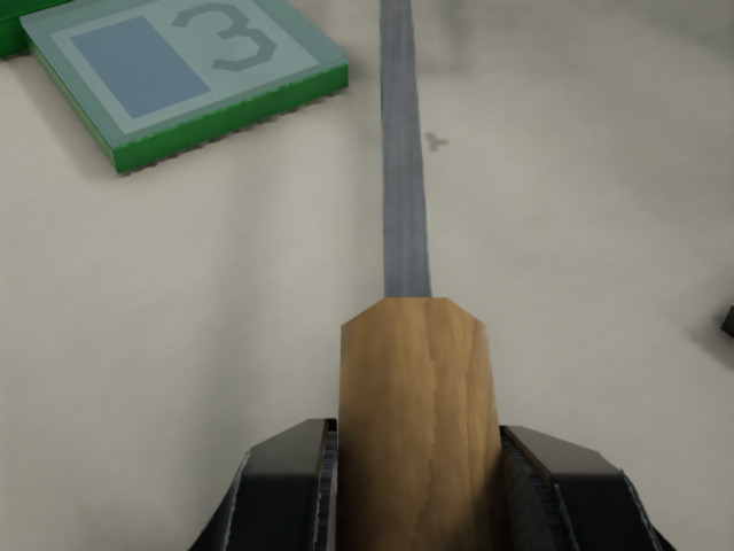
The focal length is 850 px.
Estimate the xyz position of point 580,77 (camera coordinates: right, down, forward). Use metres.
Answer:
(0.058, -0.053, 0.230)

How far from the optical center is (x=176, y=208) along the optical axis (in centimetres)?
19.4

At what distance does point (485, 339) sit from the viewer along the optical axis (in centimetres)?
10.9

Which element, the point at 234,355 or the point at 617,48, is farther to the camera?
the point at 617,48

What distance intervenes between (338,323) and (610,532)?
10.6 cm

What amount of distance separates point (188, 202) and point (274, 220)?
0.068ft

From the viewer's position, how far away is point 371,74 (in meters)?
0.230

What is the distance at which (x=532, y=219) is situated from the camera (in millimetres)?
192

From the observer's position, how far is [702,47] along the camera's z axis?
0.788 ft

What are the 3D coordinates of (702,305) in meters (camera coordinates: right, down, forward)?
(0.069, 0.006, 0.175)

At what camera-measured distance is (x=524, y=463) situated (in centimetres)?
8.8

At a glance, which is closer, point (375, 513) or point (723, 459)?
point (375, 513)

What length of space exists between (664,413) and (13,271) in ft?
0.440

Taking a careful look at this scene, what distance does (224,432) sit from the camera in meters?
0.154

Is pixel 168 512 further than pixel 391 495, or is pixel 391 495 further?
pixel 168 512

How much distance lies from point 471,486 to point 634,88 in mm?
165

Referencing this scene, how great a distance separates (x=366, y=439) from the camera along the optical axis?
3.78 inches

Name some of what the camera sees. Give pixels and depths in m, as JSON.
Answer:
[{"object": "utensil", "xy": [392, 428], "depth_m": 0.094}]
